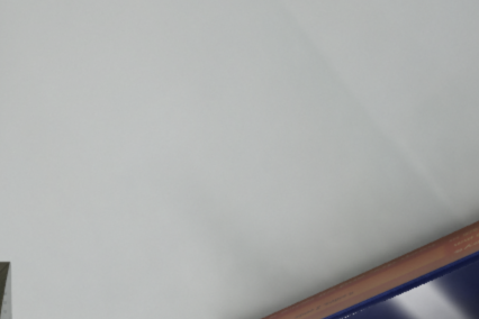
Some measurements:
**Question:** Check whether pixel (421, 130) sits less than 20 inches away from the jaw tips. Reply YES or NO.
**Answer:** YES

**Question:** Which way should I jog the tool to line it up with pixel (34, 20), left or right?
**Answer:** left

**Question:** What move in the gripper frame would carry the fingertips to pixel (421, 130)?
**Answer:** 3.8 inches to the right, 1.7 inches down and 8.7 inches forward

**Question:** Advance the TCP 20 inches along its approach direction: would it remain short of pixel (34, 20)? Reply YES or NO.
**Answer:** NO

